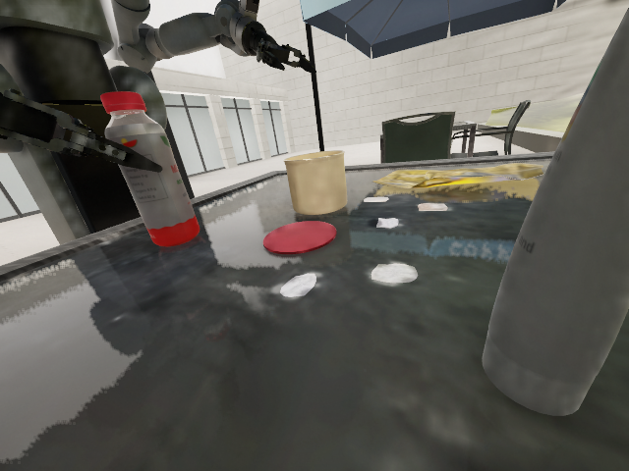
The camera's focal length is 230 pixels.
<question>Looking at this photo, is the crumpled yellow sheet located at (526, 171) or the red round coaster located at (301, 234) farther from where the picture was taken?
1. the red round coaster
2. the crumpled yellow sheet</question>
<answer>2.</answer>
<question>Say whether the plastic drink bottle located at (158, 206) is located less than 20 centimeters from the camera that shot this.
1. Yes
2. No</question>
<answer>2.</answer>
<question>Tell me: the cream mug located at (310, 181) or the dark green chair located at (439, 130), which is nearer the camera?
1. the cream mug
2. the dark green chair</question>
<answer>1.</answer>
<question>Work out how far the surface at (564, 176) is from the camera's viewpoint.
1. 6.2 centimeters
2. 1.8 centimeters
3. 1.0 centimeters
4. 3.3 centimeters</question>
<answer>1.</answer>
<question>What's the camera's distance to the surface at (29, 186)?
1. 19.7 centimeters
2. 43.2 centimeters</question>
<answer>2.</answer>
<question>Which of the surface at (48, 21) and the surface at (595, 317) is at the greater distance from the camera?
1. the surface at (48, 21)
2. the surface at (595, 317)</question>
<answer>1.</answer>
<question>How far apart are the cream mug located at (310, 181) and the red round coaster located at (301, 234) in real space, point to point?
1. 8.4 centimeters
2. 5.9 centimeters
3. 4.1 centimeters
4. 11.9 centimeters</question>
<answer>1.</answer>
